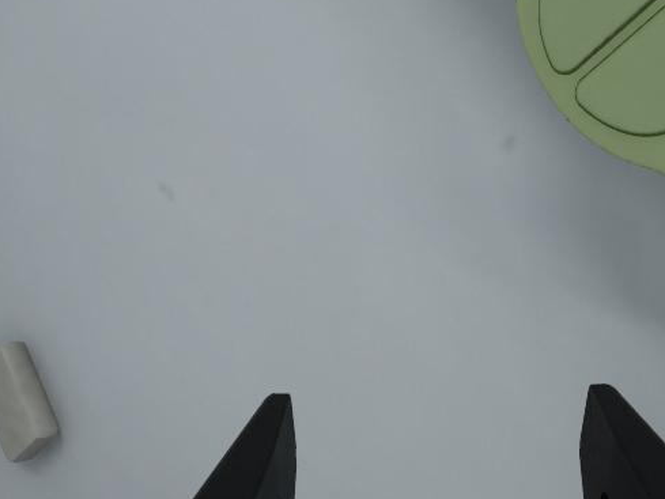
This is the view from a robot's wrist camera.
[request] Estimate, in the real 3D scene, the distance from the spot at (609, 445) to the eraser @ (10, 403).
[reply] approximately 27.1cm
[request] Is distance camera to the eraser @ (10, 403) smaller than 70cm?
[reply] yep
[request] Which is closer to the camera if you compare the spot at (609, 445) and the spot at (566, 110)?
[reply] the spot at (609, 445)
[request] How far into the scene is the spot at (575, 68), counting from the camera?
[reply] approximately 17.3cm
